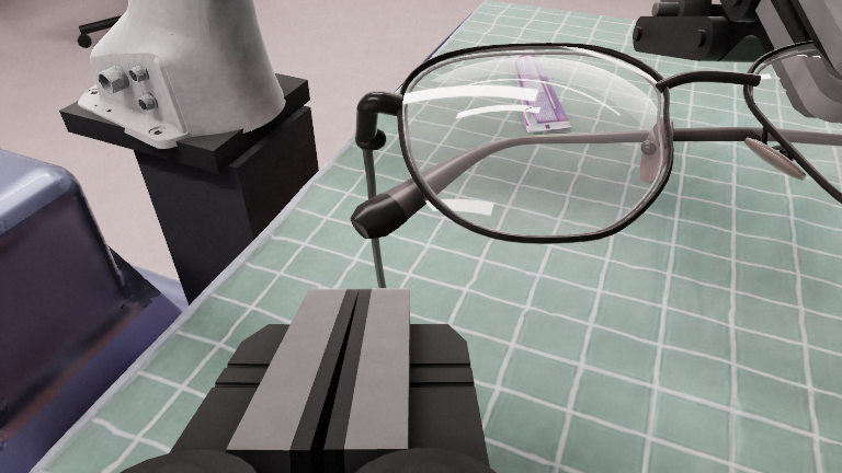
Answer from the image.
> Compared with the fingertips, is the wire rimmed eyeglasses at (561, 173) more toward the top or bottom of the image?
The wire rimmed eyeglasses at (561, 173) is nearer the top of the image than the fingertips.
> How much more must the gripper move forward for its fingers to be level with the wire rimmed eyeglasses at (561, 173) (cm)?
Something like 3.3 centimetres.
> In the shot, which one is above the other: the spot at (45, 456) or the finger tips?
The finger tips appear above the spot at (45, 456) in the shot.
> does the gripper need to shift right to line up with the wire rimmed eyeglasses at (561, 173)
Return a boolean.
true
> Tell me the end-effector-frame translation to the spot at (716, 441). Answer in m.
Move the gripper 0.188 metres to the right, 0.186 metres down and 0.242 metres forward.
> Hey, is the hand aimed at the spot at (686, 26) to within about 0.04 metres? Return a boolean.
false
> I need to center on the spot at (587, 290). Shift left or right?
Right for the spot at (587, 290).
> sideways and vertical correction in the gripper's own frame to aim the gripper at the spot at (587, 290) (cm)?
The in-plane displacement from the gripper axis to the spot at (587, 290) amounts to 13.7 centimetres to the right and 13.7 centimetres down.
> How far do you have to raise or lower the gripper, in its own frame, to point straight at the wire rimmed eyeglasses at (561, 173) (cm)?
Move 2.1 centimetres up.
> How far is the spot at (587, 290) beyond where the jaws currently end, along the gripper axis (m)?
I'd say 0.362 metres.
